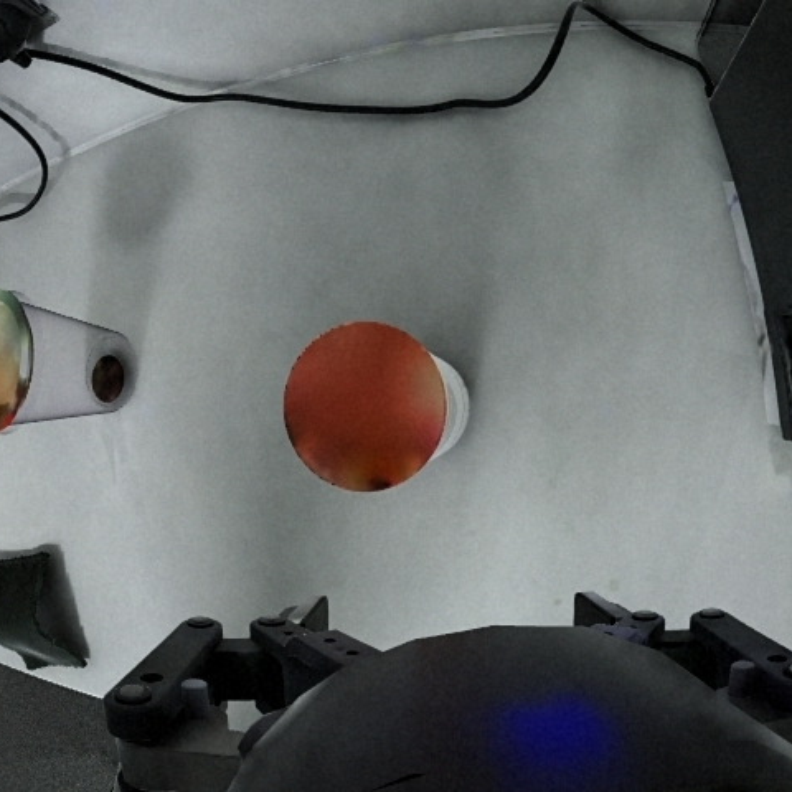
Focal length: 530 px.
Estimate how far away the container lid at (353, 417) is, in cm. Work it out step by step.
Physical span ≈ 7.5 cm
Edge pixels: (306, 465), (423, 348)
Apparent span = √((423 − 306)² + (465 − 348)²) = 165 px
Distance = focal length × physical span / apparent span = 530 × 7.5 / 165 = 24.1 cm
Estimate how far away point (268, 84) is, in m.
0.394
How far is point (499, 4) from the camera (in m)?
0.326
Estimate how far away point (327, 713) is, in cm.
4.7
